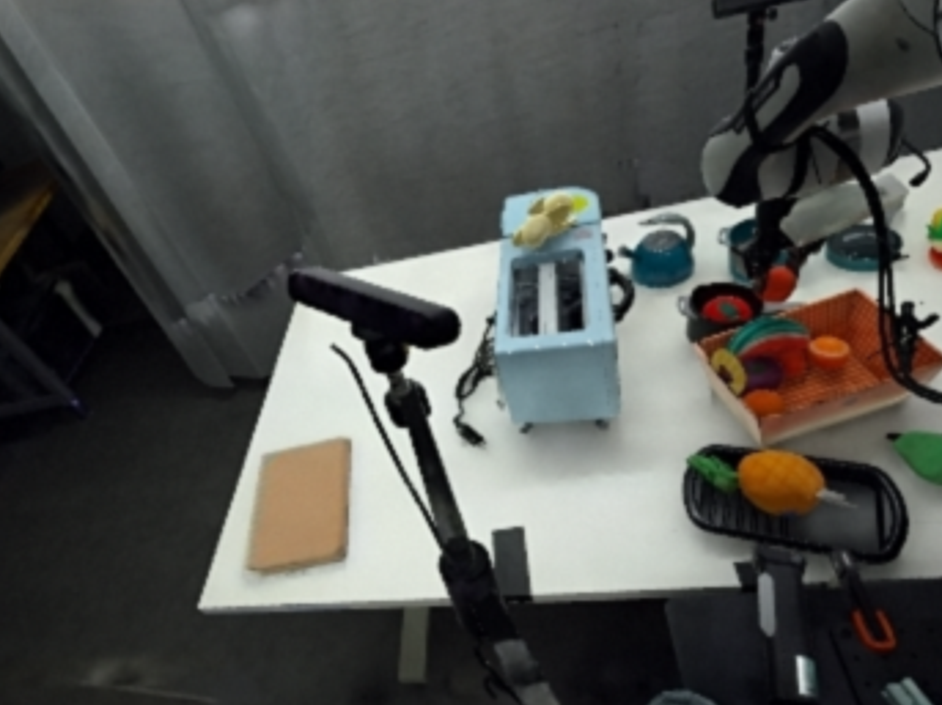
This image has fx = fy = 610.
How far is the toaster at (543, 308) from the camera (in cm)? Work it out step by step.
Real span ≈ 20.2 cm
Opposite edges: (497, 303), (623, 319)
Apparent span = √((623 − 497)² + (319 − 303)²) = 127 px
Depth = focal length × real span ÷ apparent span = 610 × 20.2 ÷ 127 = 97.0 cm
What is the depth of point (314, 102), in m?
1.728
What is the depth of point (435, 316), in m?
0.444
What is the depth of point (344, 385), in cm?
131.9
